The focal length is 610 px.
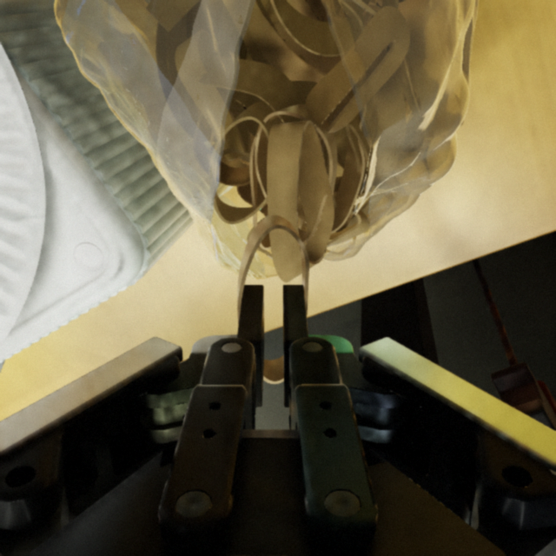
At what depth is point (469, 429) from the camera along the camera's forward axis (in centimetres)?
12.9

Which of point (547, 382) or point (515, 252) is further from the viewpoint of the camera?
point (547, 382)

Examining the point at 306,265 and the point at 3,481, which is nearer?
the point at 3,481

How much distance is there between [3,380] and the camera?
19.29 inches

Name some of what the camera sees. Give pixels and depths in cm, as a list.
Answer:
- rubber band (252, 245): 18.6 cm

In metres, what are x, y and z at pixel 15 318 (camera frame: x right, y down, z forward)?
(-0.104, 0.016, 0.240)

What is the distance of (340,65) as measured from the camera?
206 millimetres

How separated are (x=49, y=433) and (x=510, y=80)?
1.039 ft

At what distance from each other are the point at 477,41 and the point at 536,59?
0.034 metres

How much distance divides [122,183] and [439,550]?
188 mm

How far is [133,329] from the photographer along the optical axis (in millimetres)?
452

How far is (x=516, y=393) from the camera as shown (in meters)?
0.355

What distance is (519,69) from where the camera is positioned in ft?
1.120

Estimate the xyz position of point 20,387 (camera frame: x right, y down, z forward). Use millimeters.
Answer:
(-207, 88, 491)

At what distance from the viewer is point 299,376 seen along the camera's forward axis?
14.4cm

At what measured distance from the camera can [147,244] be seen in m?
0.246

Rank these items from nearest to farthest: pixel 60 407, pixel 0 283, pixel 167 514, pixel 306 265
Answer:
pixel 167 514 < pixel 60 407 < pixel 306 265 < pixel 0 283

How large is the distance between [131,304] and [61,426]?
0.321 meters
